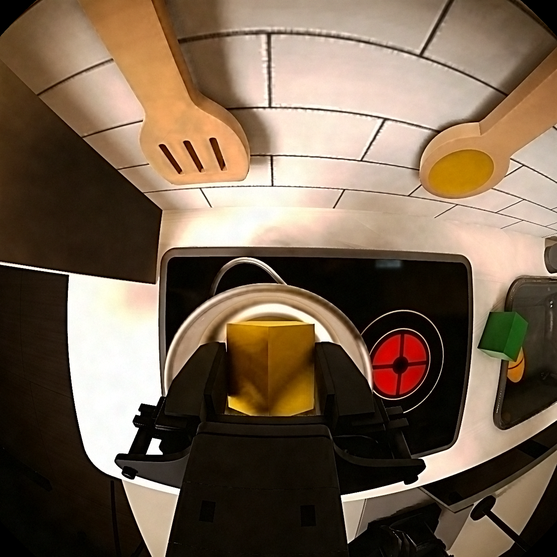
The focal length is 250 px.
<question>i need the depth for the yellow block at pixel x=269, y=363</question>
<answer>about 9.5 cm</answer>
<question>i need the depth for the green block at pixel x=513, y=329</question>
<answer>about 15.3 cm</answer>
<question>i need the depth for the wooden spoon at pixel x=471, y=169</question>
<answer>about 8.1 cm</answer>
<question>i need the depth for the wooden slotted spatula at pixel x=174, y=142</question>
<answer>about 7.6 cm</answer>
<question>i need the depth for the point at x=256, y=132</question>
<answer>about 10.5 cm</answer>
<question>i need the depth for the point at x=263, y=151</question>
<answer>about 12.1 cm</answer>
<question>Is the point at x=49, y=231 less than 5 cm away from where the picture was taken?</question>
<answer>nope</answer>
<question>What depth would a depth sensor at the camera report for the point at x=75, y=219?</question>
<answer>about 9.5 cm</answer>
